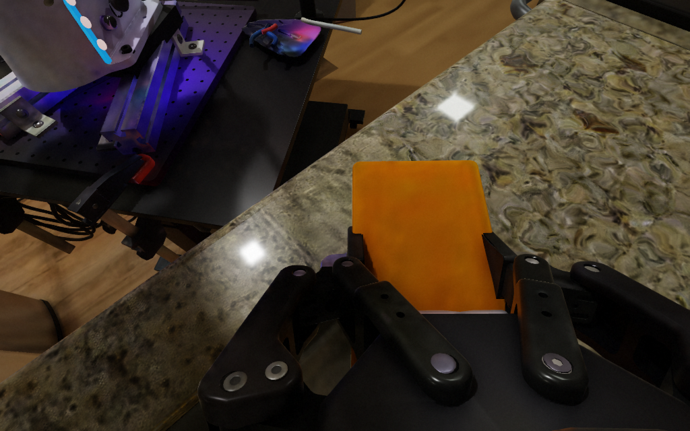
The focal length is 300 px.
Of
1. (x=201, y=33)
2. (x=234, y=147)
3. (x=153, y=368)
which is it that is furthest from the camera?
(x=201, y=33)

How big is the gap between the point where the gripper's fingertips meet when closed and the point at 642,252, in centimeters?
17.1

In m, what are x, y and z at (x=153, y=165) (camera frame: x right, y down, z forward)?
(-0.252, -0.066, 0.401)

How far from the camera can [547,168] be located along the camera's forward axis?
9.68 inches

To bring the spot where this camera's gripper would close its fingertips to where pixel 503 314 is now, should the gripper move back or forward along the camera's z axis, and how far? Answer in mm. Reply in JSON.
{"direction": "back", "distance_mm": 77}

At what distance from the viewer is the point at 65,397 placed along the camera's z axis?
184 mm

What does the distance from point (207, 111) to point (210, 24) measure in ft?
0.69

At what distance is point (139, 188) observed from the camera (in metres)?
0.40

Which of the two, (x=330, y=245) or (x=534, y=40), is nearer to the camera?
(x=330, y=245)

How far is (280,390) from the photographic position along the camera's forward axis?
0.07m

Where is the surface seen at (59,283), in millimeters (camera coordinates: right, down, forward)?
(-1057, 253, 1129)

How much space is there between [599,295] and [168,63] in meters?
0.59

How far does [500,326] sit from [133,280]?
1335mm

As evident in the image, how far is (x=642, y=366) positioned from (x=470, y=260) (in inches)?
2.51

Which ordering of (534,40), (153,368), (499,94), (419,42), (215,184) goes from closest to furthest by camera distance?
(153,368) → (499,94) → (534,40) → (215,184) → (419,42)

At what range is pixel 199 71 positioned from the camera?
49.3 cm

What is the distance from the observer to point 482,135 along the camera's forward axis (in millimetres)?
266

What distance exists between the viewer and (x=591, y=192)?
234 mm

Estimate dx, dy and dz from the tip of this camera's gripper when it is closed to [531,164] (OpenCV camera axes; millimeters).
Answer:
(114, -54, 78)

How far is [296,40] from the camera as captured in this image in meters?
0.51

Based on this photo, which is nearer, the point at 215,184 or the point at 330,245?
the point at 330,245

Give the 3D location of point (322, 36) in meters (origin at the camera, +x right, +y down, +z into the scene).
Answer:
(-0.040, -0.319, 0.543)

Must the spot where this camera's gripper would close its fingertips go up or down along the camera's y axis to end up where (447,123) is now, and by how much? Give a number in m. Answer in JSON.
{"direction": "up", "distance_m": 0.095}

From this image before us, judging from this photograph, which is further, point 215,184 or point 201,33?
point 201,33

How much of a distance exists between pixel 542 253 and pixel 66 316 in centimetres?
144.3

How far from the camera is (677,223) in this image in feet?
0.72

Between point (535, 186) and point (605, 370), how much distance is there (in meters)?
0.20
